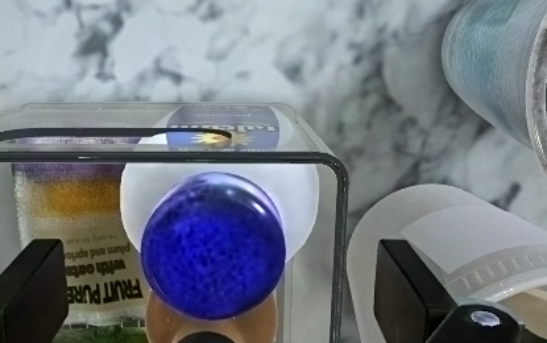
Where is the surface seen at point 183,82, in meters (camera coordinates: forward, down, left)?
(0.275, -0.045, 0.046)

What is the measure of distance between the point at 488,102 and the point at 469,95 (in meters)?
0.022

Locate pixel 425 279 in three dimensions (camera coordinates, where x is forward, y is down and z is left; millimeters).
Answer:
(117, 22, -31)

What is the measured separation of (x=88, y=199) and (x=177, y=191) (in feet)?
0.434

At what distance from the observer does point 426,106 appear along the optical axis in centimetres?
28.5

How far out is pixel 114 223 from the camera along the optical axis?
10.49 inches

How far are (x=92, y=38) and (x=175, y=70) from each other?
0.043 meters

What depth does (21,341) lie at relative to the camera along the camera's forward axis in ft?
0.356

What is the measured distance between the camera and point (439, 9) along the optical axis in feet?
0.896

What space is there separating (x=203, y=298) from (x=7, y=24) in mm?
192

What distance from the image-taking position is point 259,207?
0.475ft

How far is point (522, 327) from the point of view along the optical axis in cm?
10.6

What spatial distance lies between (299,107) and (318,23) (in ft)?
0.138

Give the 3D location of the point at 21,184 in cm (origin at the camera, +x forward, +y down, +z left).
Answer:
(26.1, 0.6, 12.3)

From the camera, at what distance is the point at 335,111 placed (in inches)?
11.15

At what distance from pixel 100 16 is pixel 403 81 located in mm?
154

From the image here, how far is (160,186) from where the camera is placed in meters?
0.164

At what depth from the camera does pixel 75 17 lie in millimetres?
264
